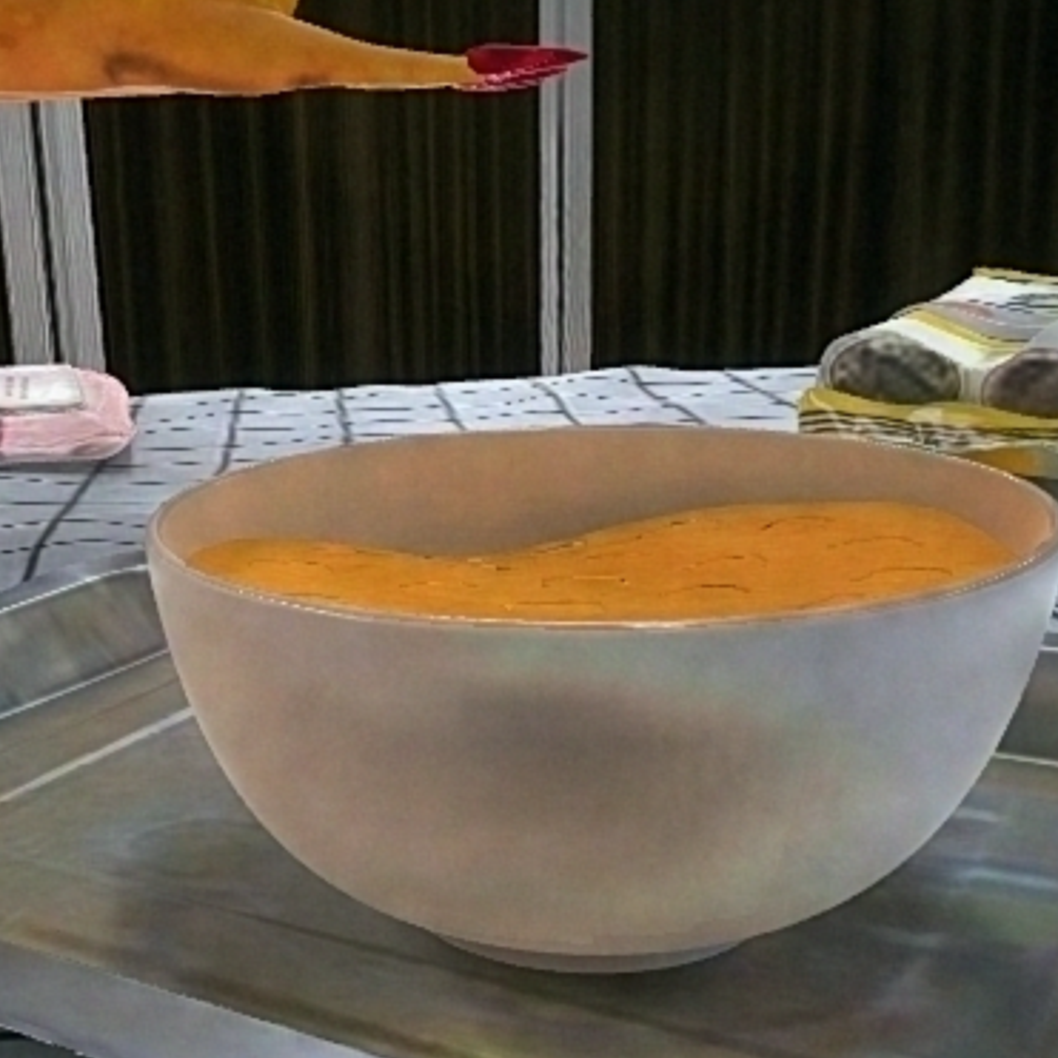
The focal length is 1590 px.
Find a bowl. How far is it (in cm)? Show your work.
Position in the image: (432, 751)
Opposite edges: (188, 698), (1020, 698)
Size in the image = 1020 - 188 = 832 px
Real size ≈ 9.2 cm
Distance from the camera = focal length × real size / size in the image = 1590 × 9.2 / 832 = 17.6 cm
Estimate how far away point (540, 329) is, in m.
1.312
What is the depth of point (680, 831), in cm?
16.2
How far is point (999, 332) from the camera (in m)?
0.528
